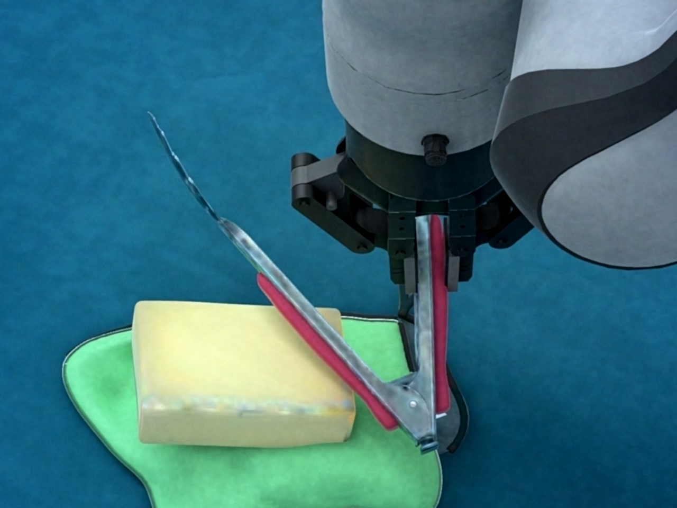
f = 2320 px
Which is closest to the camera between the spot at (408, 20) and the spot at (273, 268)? The spot at (408, 20)
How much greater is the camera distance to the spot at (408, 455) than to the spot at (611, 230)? 314 mm
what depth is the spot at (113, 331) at 1202 mm
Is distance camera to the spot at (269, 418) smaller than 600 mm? No
